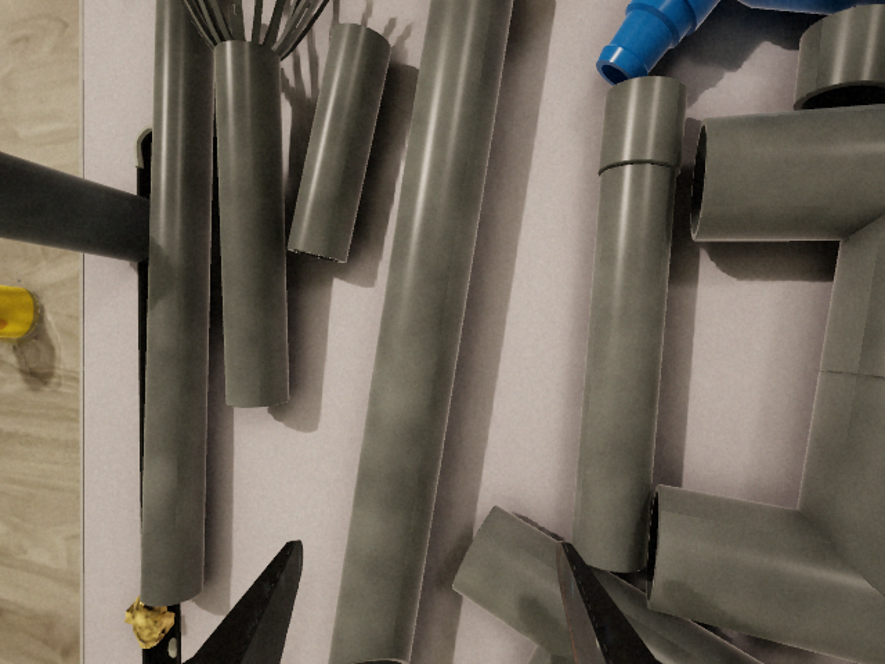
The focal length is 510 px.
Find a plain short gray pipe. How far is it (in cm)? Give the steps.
Position in the image: (313, 213)
Edges: (315, 257), (364, 26)
Apparent span = sqrt((364 - 315)^2 + (257 - 26)^2) = 236 px
True span ≈ 7.9 cm
Depth = focal length * true span / apparent span = 510 * 7.9 / 236 = 17.1 cm
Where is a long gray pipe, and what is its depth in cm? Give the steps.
Position in the image: (434, 246)
Edges: (380, 325), (460, 338)
Apparent span = sqrt((460 - 380)^2 + (338 - 325)^2) = 81 px
True span ≈ 2.5 cm
Depth = focal length * true span / apparent span = 510 * 2.5 / 81 = 15.7 cm
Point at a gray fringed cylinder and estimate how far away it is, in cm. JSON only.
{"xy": [260, 127], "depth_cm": 17.5}
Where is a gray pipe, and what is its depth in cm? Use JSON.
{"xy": [170, 450], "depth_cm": 19.3}
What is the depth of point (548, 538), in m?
0.15
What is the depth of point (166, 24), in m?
0.20
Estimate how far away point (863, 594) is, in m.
0.11
